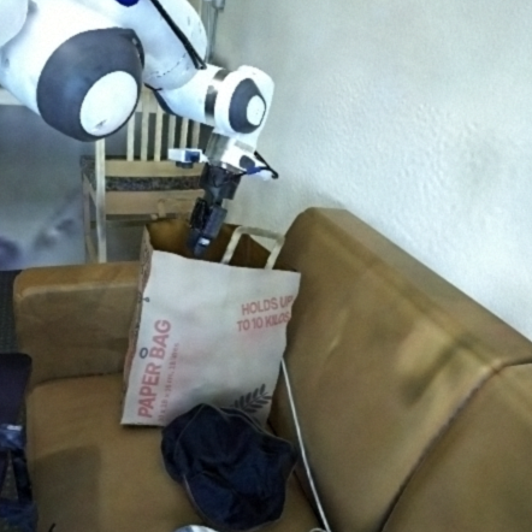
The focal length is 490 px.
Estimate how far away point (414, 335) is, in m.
0.781
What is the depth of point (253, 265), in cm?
101.7
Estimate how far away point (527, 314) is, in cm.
75.2
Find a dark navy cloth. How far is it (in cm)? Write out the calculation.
Pixel: (197, 447)
Edge pixels: (161, 450), (286, 486)
Apparent size = sqrt((286 - 161)**2 + (486 - 450)**2) = 130 px
Actual size ~ 24.1 cm
Distance from the camera = focal length * actual size / apparent size = 490 * 24.1 / 130 = 90.8 cm
